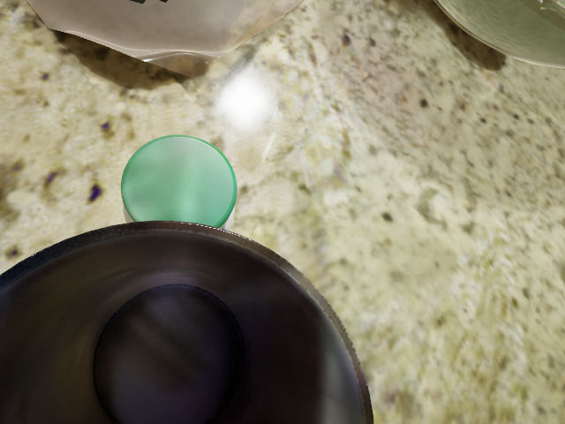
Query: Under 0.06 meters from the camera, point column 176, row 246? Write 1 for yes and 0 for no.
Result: 0
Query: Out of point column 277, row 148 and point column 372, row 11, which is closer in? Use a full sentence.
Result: Looking at point column 277, row 148 and point column 372, row 11, what sits nearer the lens is point column 277, row 148.
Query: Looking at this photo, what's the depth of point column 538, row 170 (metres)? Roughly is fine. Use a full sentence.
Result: Point column 538, row 170 appears at a camera distance of 0.30 meters.
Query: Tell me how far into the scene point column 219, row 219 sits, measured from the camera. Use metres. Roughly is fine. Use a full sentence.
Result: The z-distance from the camera to point column 219, row 219 is 0.13 meters.
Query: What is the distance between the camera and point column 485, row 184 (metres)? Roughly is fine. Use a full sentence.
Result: Looking through the camera, point column 485, row 184 is about 0.28 meters away.
